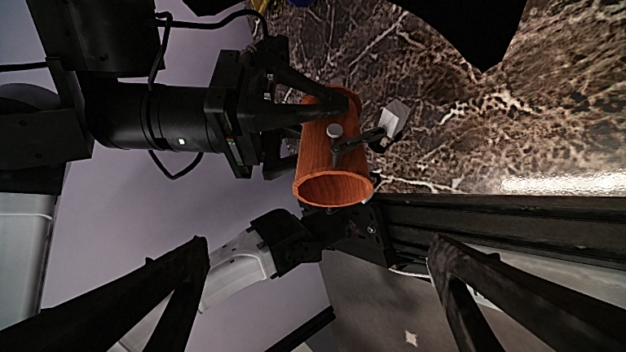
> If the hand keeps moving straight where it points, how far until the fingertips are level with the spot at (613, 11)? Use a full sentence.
Moving straight along its axis, the tool tip reaches the level of the spot at (613, 11) after 10.4 centimetres.
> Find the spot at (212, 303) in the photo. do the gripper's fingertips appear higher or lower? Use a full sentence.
The gripper's fingertips are higher in the photo.
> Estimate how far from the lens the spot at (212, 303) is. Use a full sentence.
In this image, the depth of the spot at (212, 303) is roughly 32.8 centimetres.
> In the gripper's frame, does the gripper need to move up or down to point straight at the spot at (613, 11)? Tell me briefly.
Go up.
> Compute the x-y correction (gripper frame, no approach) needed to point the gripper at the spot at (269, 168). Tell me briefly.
The gripper should go 4.3 centimetres left and 2.9 centimetres down.
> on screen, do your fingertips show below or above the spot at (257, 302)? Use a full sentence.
The fingertips appear above the spot at (257, 302) in the 2D image.
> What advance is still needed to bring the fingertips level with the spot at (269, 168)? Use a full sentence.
The forward distance from the fingertips along the tool axis to the spot at (269, 168) is 13.9 centimetres.
